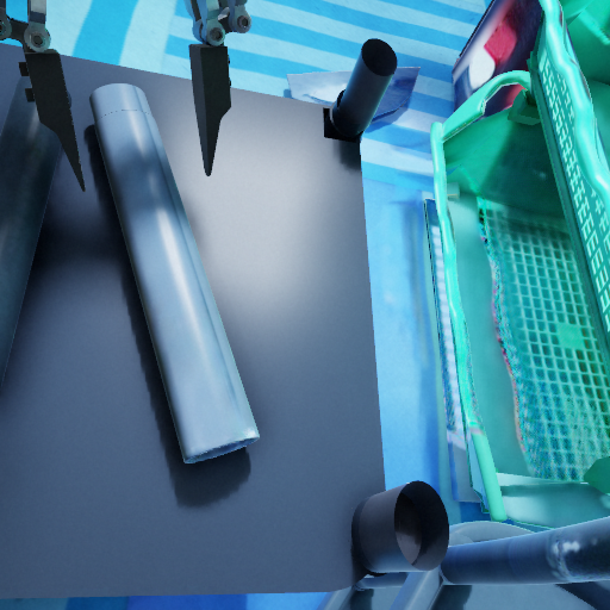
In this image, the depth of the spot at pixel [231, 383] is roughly 9.2 inches.
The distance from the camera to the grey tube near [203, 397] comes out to 8.9 inches.
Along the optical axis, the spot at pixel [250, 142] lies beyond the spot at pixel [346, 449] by 2.7 inches.
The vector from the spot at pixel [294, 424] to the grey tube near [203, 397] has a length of 2.0 inches.
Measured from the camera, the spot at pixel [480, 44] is 34.8 inches away.
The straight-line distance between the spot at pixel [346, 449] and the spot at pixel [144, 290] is 4.7 inches.
